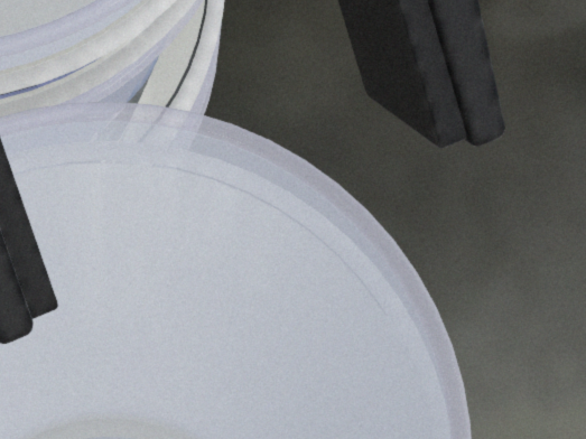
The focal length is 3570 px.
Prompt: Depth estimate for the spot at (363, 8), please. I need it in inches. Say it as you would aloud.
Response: Fifteen inches.

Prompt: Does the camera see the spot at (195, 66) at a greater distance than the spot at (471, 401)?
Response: No.

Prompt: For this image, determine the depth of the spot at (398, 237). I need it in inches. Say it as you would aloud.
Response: Twenty-nine inches.

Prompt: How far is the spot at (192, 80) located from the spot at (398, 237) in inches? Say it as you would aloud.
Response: Seven inches.

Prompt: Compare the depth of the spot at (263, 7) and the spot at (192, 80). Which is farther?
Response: The spot at (263, 7).

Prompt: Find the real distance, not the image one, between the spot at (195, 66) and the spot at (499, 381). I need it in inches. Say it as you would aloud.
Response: Seven inches.

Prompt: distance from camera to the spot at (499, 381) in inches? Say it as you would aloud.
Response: Twenty-nine inches.

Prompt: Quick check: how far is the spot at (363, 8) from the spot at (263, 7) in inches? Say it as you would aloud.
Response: Fifteen inches.

